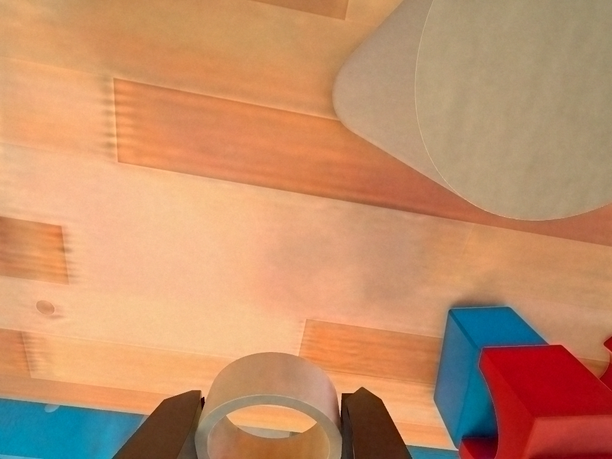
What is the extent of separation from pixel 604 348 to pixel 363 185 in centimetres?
15.1

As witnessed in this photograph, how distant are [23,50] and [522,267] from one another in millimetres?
207

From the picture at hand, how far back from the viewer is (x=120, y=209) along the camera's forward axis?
12.5cm

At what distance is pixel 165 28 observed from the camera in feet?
0.331

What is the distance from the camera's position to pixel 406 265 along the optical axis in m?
0.135

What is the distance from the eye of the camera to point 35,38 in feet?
0.334

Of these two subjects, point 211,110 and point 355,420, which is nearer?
point 355,420

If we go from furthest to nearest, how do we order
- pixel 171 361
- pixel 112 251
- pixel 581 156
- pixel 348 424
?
pixel 171 361, pixel 112 251, pixel 348 424, pixel 581 156

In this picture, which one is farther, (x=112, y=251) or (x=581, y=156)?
(x=112, y=251)

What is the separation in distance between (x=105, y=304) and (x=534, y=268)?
0.635 ft

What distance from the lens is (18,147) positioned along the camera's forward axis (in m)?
0.115

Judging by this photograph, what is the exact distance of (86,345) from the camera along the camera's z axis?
0.496ft

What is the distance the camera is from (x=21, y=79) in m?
0.106

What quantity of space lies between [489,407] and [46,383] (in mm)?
214

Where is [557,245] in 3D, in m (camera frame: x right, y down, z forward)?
(0.107, 0.007, 0.132)

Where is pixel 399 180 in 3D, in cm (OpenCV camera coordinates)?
(3.7, -1.9, 12.1)

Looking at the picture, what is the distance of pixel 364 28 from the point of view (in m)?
0.101

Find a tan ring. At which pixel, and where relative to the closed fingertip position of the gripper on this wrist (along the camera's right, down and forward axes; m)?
(275, 374), offset (0.002, -0.017, -0.014)
